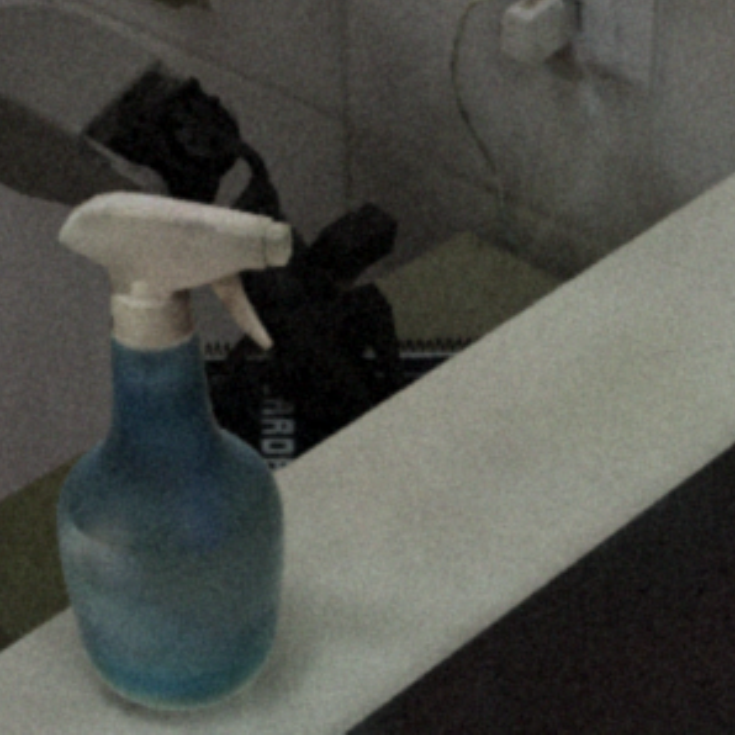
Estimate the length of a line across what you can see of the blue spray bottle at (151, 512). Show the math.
Physical span ≈ 9.6 cm
Endpoints: (57, 521), (283, 501)
Span in the image = √((283 − 57)² + (521 − 501)²) = 227 px
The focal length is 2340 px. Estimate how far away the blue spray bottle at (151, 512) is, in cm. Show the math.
Depth = focal length × physical span ÷ span in the image = 2340 × 9.6 ÷ 227 = 99.0 cm
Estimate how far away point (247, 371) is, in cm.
148.9
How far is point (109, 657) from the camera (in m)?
0.996
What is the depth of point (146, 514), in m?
0.956
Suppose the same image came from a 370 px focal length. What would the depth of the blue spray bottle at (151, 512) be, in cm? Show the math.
Depth = focal length × physical span ÷ span in the image = 370 × 9.6 ÷ 227 = 15.6 cm
